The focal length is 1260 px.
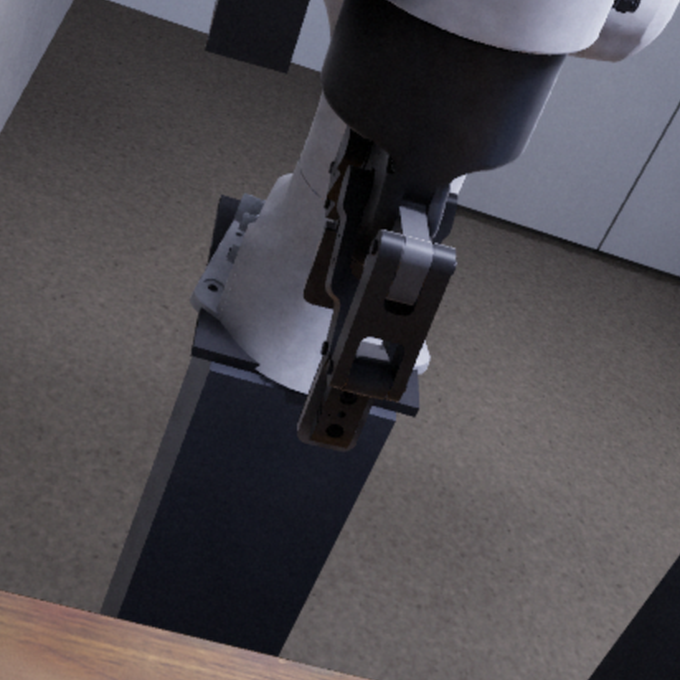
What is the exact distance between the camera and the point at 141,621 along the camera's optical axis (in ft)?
3.462

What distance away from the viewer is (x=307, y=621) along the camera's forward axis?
1.892 meters

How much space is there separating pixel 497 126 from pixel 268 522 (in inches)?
24.86

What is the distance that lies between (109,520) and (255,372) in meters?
1.078

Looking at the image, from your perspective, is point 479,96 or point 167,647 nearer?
point 479,96

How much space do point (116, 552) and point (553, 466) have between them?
0.886 m

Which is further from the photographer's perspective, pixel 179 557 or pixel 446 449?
pixel 446 449

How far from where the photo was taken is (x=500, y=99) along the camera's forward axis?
38.7cm

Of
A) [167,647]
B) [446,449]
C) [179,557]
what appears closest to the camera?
[167,647]

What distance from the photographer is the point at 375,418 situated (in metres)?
0.913

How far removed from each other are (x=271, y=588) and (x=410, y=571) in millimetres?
1038

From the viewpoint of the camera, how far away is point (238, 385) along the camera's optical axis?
2.939 feet

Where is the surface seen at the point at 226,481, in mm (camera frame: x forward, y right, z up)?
(954, -85, -106)

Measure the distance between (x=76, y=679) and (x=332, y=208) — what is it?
31.4 cm

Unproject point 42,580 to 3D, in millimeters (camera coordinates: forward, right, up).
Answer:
(1789, -416, -335)

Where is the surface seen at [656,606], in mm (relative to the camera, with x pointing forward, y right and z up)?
(1219, 305, -256)

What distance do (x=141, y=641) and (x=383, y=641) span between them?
4.138 feet

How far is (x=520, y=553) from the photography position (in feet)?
7.075

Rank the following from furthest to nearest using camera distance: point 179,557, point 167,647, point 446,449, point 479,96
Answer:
point 446,449
point 179,557
point 167,647
point 479,96

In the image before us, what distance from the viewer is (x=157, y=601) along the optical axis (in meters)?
1.040

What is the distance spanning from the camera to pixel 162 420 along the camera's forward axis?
6.923 feet

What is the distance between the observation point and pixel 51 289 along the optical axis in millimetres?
2267
